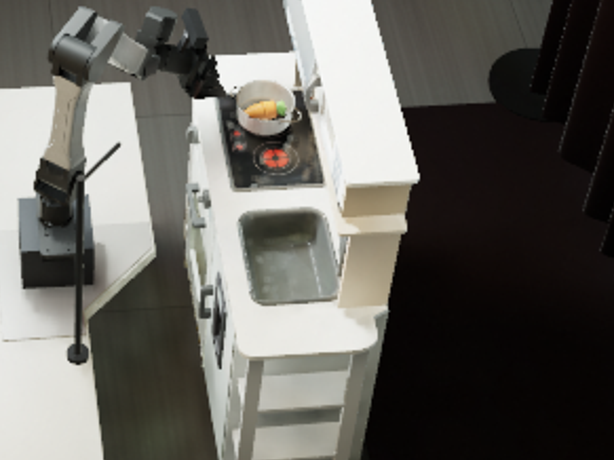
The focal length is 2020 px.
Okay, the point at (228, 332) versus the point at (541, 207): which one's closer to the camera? The point at (228, 332)
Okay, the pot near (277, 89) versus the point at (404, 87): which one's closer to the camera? The pot near (277, 89)
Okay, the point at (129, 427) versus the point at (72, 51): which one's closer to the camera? The point at (72, 51)
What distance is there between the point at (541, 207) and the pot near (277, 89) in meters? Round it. 0.9m
